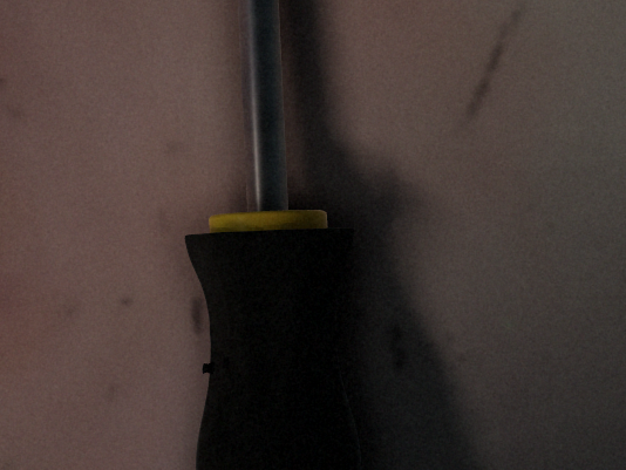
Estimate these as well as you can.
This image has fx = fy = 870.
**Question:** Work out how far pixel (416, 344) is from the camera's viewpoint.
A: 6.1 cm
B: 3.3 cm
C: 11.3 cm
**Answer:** C: 11.3 cm

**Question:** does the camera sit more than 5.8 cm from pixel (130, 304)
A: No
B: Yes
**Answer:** B: Yes

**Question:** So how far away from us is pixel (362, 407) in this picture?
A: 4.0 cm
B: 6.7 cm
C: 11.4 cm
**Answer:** C: 11.4 cm

